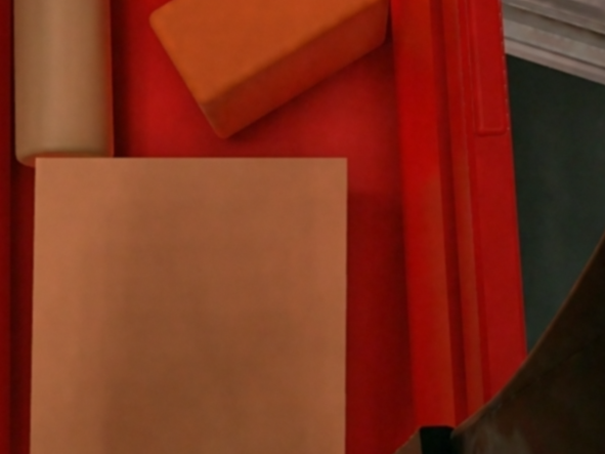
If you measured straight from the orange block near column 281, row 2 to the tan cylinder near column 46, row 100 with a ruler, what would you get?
~53 millimetres
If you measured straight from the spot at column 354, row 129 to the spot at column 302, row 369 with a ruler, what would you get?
~61 millimetres
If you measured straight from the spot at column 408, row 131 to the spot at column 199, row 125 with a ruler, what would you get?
~50 millimetres
